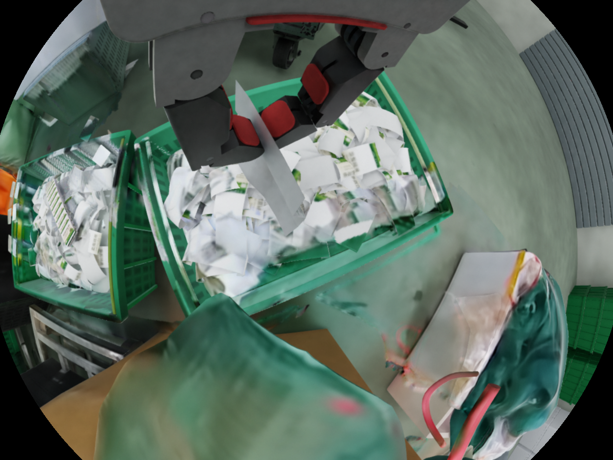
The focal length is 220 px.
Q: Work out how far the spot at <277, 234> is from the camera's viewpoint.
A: From the viewpoint of this photo, the spot at <277, 234> is 365 mm away.
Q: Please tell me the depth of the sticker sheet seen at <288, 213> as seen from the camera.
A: The z-distance from the camera to the sticker sheet seen at <288, 213> is 318 mm.
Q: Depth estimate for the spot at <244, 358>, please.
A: From the viewpoint of this photo, the spot at <244, 358> is 124 mm away.
